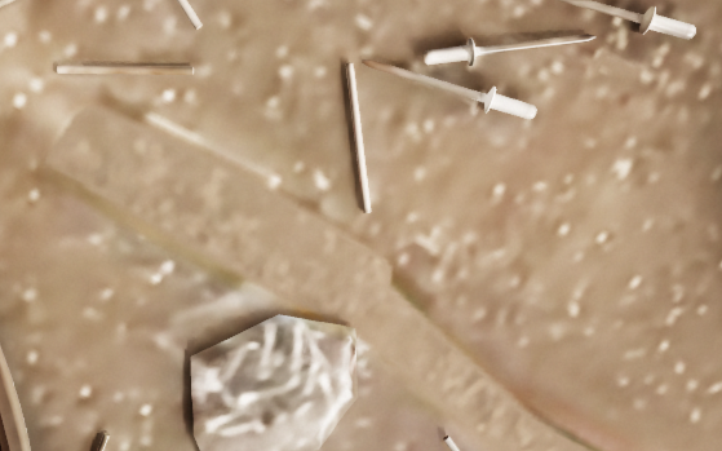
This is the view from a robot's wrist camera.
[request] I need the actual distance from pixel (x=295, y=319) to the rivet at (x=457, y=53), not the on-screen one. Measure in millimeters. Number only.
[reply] 73
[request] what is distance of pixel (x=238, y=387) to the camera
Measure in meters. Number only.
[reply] 0.175
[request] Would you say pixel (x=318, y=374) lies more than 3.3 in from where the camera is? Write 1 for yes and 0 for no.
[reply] 1
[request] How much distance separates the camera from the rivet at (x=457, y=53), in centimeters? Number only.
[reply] 17.1
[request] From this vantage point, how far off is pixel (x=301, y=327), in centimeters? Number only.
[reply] 17.5
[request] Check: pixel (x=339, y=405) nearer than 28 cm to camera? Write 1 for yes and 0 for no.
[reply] 1
